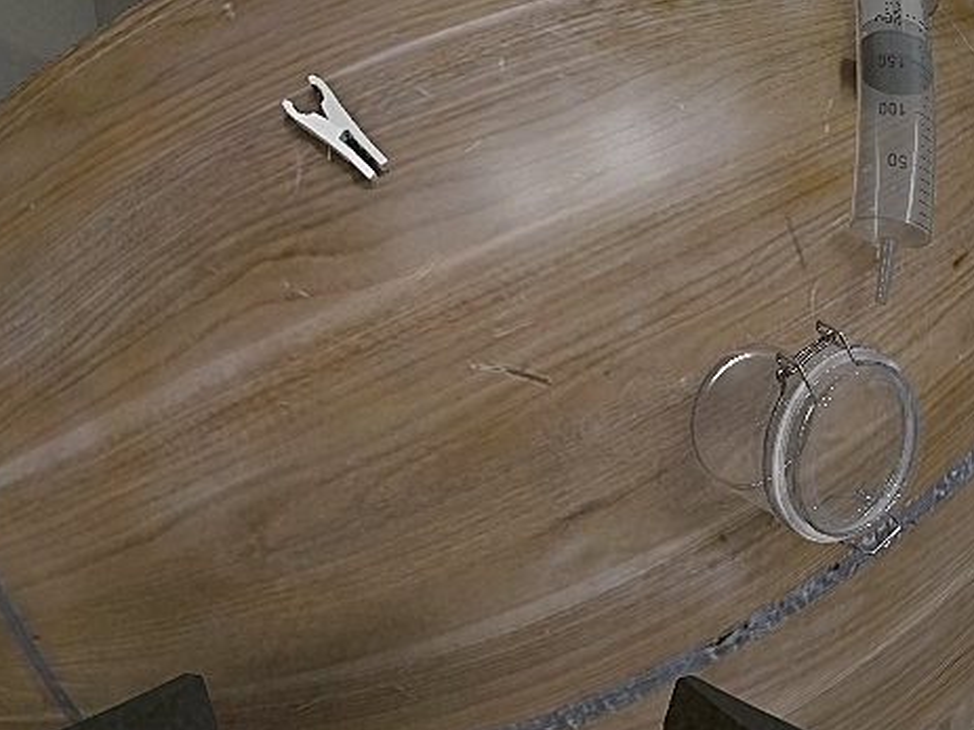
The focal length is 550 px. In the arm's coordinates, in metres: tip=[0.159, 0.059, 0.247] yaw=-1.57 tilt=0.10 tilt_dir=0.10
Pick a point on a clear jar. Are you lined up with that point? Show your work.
Clear jar: at (779, 438)
Going straight down, the gripper lands at: (448, 458)
Offset right in the image ~ 0.120 m
Offset up in the image ~ 0.023 m
Image right, in the arm's axes = (cos(yaw), sin(yaw)) = (cos(-1.57), sin(-1.57)) = (0.001, -1.000)
Image up, in the arm's axes = (-sin(yaw), cos(yaw)) = (1.000, 0.001)
Move = offset right * image right + offset up * image up = 0.120 * (0.001, -1.000) + 0.023 * (1.000, 0.001) = (0.023, -0.120) m
Target = tip + move = (0.159, 0.059) + (0.023, -0.120) = (0.182, -0.061) m
Length of the move = sqrt(0.023**2 + (-0.120)**2) = 0.122 m
Lined up (within 0.02 m)? 0.122 >= 0.02, so no
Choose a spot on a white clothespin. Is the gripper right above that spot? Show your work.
White clothespin: at (339, 120)
Going straight down, the gripper lands at: (448, 458)
Offset right in the image ~ -0.049 m
Offset up in the image ~ 0.155 m
Image right, in the arm's axes = (cos(yaw), sin(yaw)) = (cos(-1.57), sin(-1.57)) = (0.001, -1.000)
Image up, in the arm's axes = (-sin(yaw), cos(yaw)) = (1.000, 0.001)
Move = offset right * image right + offset up * image up = -0.049 * (0.001, -1.000) + 0.155 * (1.000, 0.001) = (0.155, 0.049) m
Target = tip + move = (0.159, 0.059) + (0.155, 0.049) = (0.314, 0.108) m
Length of the move = sqrt(0.155**2 + 0.049**2) = 0.163 m
Lined up (within 0.02 m)? 0.163 >= 0.02, so no
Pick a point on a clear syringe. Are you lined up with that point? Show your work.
Clear syringe: at (884, 11)
Going straight down, the gripper lands at: (448, 458)
Offset right in the image ~ 0.242 m
Offset up in the image ~ 0.239 m
Image right, in the arm's axes = (cos(yaw), sin(yaw)) = (cos(-1.57), sin(-1.57)) = (0.001, -1.000)
Image up, in the arm's axes = (-sin(yaw), cos(yaw)) = (1.000, 0.001)
Move = offset right * image right + offset up * image up = 0.242 * (0.001, -1.000) + 0.239 * (1.000, 0.001) = (0.239, -0.242) m
Target = tip + move = (0.159, 0.059) + (0.239, -0.242) = (0.398, -0.183) m
Length of the move = sqrt(0.239**2 + (-0.242)**2) = 0.340 m
Lined up (within 0.02 m)? 0.340 >= 0.02, so no
